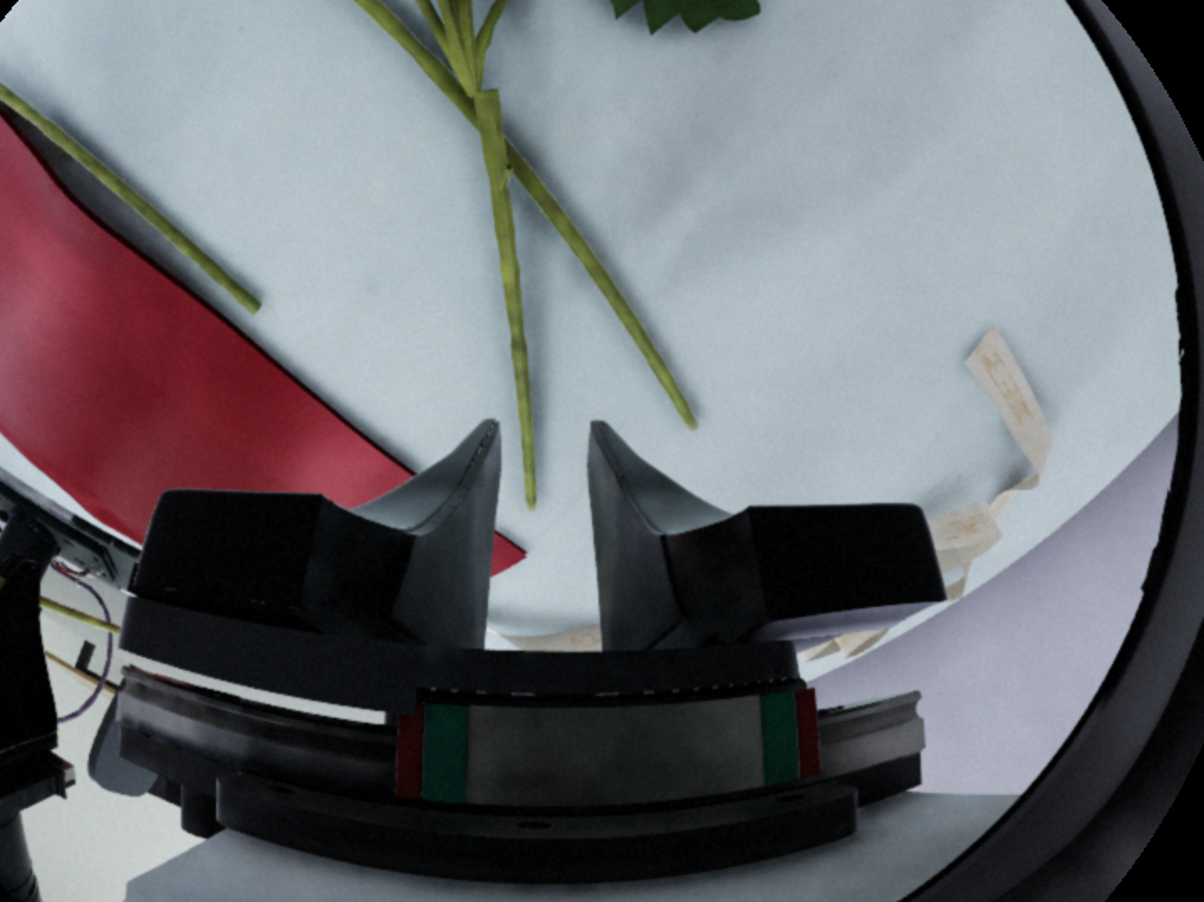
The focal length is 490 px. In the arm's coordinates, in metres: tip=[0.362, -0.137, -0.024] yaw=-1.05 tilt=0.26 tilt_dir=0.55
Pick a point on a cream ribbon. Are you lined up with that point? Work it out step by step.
Cream ribbon: at (1005, 388)
Spot straight below the gripper: (548, 339)
Offset right in the image ≈ 0.238 m
Offset up in the image ≈ -0.002 m
Image right, in the arm's axes = (cos(yaw), sin(yaw)) = (cos(-1.05), sin(-1.05)) = (0.498, -0.867)
Image up, in the arm's axes = (-sin(yaw), cos(yaw)) = (0.867, 0.498)
Move = offset right * image right + offset up * image up = 0.238 * (0.498, -0.867) + (-0.002) * (0.867, 0.498) = (0.117, -0.207) m
Goal = tip + move = (0.362, -0.137) + (0.117, -0.207) = (0.479, -0.344) m
Length of the move = sqrt(0.117^2 + (-0.207)^2) = 0.238 m
Lined up (within 0.02 m)? 0.238 >= 0.02, so no
